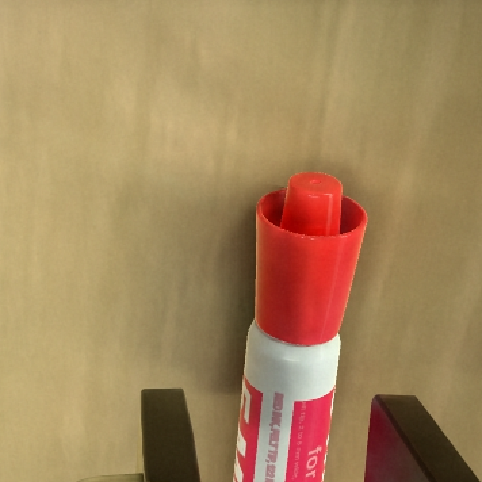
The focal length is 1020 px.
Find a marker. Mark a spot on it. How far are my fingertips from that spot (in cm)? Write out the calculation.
Where the fingertips would meet: at (272, 440), depth ≈ 17.1 cm
Marker: at (287, 451), depth ≈ 18.6 cm
Forward = object depth - fingertip depth = 18.6 - 17.1 = 1.5 cm
Right of the fingertips ≈ 0.5 cm
Down from the fingertips ≈ 0.5 cm
Straight-line distance = sqrt(forward^2 + right^2 + down^2) = sqrt(1.5^2 + 0.5^2 + 0.5^2) = 1.7 cm
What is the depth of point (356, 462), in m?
0.210
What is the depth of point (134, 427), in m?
0.206
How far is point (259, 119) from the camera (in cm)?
17.4
